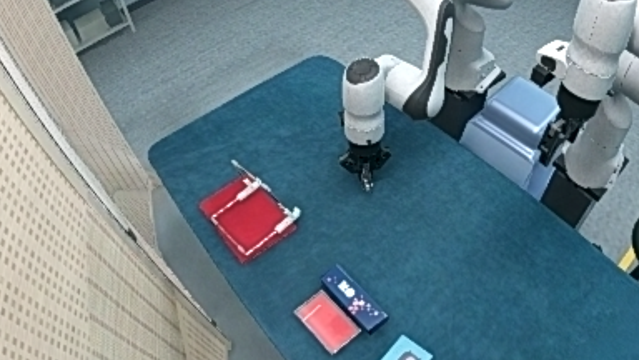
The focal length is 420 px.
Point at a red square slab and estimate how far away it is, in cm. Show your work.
Pixel: (258, 207)
Opposite edges: (221, 236), (271, 198)
Span in pixels = √((271 - 221)² + (236 - 198)²) = 63 px
Actual span ≈ 15.7 cm
Distance = focal length · actual span / span in pixels = 420 · 15.7 / 63 = 104.7 cm
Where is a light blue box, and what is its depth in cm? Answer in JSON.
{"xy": [403, 350], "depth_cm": 69.6}
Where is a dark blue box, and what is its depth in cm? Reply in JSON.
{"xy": [370, 309], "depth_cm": 79.8}
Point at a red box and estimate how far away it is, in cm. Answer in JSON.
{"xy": [323, 324], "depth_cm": 81.4}
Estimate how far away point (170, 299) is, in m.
1.086
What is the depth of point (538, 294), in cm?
77.4
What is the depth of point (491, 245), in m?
0.880
